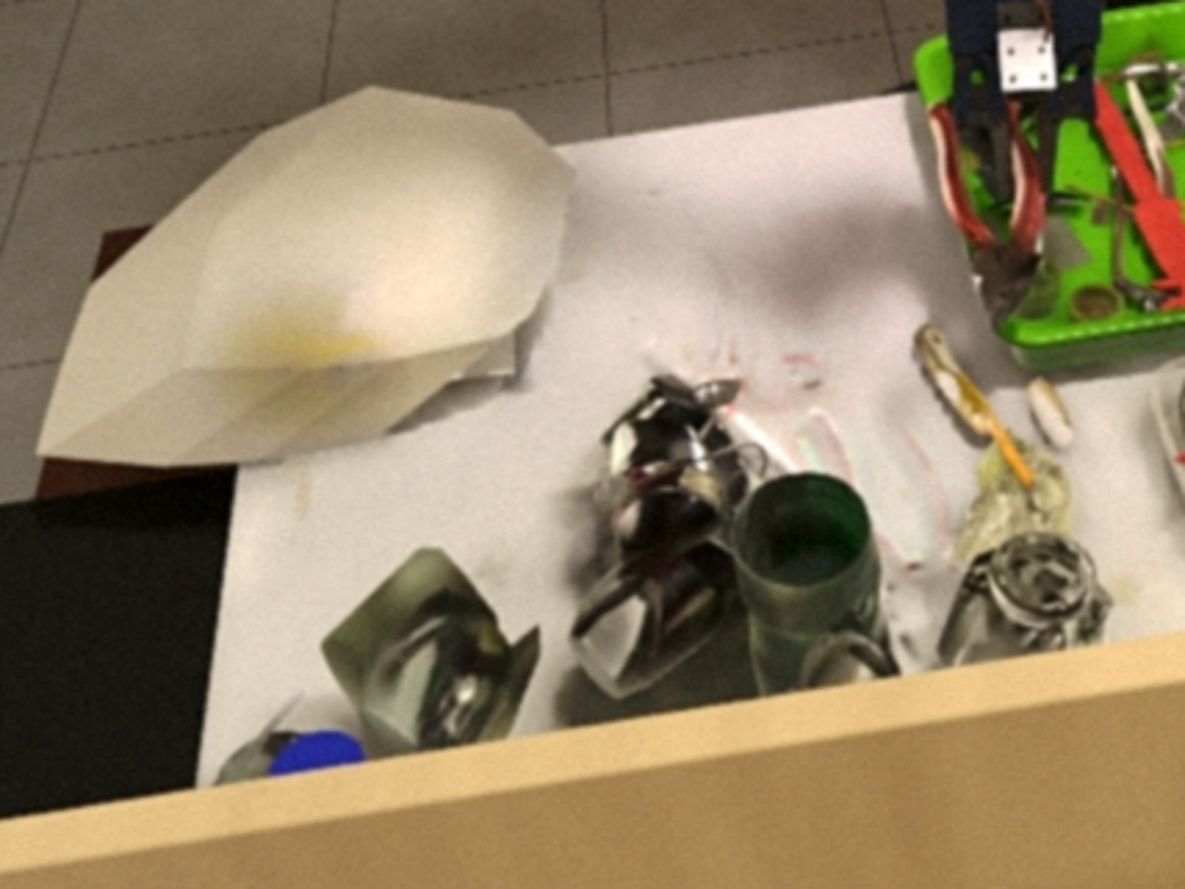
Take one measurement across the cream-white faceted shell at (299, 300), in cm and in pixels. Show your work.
Actual size ≈ 32.0 cm
Endpoints: (102, 459), (524, 122)
Apparent size = √((524 − 102)² + (459 − 122)²) = 540 px
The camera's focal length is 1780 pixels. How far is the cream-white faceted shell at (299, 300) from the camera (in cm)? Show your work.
Depth = focal length × actual size ÷ apparent size = 1780 × 32.0 ÷ 540 = 105.5 cm
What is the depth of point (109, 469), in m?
1.444
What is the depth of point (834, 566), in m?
0.879
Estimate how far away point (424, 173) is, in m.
1.122
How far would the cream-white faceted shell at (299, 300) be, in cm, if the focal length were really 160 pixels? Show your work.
Depth = focal length × actual size ÷ apparent size = 160 × 32.0 ÷ 540 = 9.5 cm
